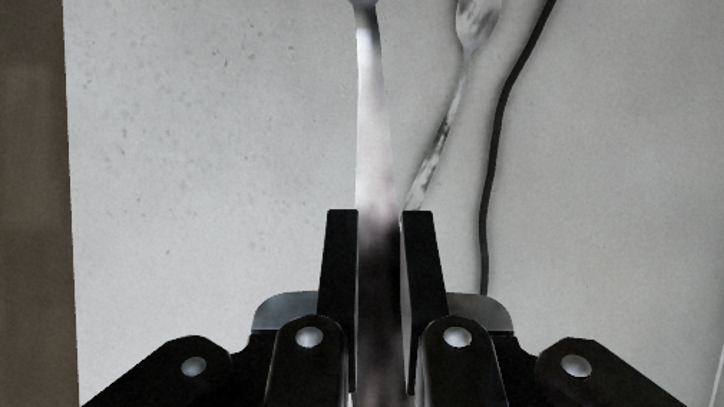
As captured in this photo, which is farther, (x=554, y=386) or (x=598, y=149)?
(x=598, y=149)

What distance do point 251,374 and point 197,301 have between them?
0.353 m

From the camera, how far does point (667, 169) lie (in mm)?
555

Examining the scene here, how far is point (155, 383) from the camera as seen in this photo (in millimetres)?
91

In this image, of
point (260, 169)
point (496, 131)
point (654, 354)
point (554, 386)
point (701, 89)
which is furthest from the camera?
point (654, 354)

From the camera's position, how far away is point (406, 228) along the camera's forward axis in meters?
0.130

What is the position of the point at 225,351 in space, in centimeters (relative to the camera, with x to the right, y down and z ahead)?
(-2.2, 2.4, 9.7)

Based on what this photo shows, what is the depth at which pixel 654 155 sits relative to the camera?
545 millimetres

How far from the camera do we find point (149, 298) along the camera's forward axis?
422mm

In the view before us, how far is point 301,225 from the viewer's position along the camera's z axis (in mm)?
447

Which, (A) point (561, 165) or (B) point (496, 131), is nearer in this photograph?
(B) point (496, 131)

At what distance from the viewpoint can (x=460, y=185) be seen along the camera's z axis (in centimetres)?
48.4

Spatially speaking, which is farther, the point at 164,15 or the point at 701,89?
the point at 701,89

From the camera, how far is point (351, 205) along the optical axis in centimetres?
45.6

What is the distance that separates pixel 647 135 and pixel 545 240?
0.441 feet

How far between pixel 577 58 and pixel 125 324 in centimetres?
40.9

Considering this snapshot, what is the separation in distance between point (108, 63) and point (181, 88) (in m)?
0.046

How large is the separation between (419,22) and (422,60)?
2.8 cm

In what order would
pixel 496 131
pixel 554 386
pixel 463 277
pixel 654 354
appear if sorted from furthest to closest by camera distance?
pixel 654 354, pixel 463 277, pixel 496 131, pixel 554 386

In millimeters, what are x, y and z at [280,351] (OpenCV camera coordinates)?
(-13, 24, 96)

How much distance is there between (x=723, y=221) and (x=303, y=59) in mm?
459

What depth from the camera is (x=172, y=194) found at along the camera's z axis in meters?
0.410

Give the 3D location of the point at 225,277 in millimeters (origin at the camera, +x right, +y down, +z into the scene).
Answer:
(-100, 54, 437)
